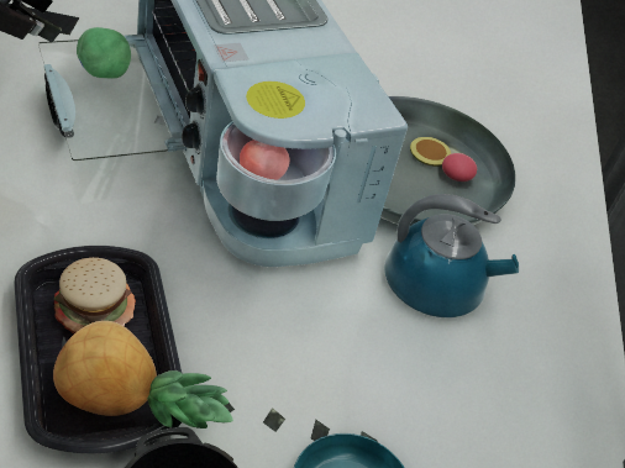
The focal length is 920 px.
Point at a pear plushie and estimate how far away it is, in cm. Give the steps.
Location: (110, 47)
Opposite edges: (76, 53), (130, 53)
Size in pixels = 130 − 76 = 54 px
Actual size ≈ 7.0 cm
Depth = focal length × actual size / size in pixels = 920 × 7.0 / 54 = 119.3 cm
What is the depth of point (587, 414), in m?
0.997
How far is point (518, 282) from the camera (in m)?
1.129
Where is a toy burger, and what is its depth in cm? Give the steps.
Location: (84, 289)
Opposite edges: (54, 299), (129, 287)
Size in pixels = √((129 − 54)² + (299 − 287)²) = 76 px
Actual size ≈ 8.2 cm
Depth = focal length × actual size / size in pixels = 920 × 8.2 / 76 = 99.3 cm
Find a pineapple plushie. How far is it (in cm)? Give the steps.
Location: (105, 363)
Opposite edges: (58, 356), (225, 398)
Size in pixels = √((225 − 58)² + (398 − 356)²) = 172 px
Actual size ≈ 16.2 cm
Depth = focal length × actual size / size in pixels = 920 × 16.2 / 172 = 86.7 cm
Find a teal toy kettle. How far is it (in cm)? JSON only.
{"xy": [460, 283], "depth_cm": 104.1}
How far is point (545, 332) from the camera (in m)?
1.075
